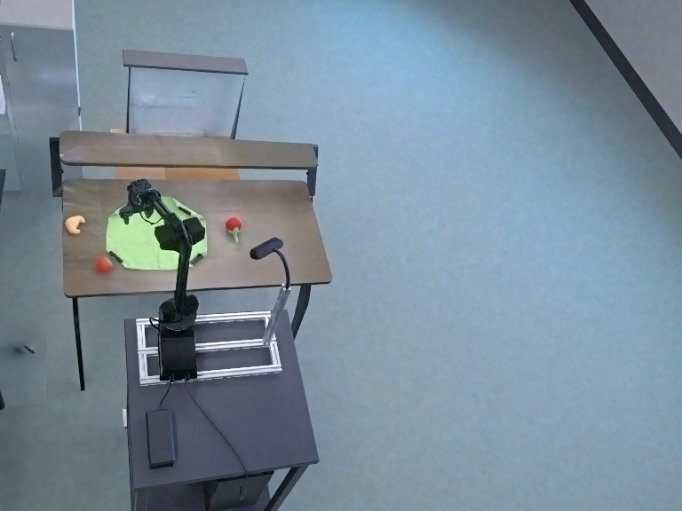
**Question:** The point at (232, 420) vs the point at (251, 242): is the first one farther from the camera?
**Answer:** no

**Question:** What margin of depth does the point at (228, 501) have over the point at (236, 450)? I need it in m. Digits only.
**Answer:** 0.40

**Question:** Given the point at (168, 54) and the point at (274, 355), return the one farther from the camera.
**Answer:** point at (168, 54)

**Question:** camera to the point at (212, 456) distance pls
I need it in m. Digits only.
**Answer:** 1.61

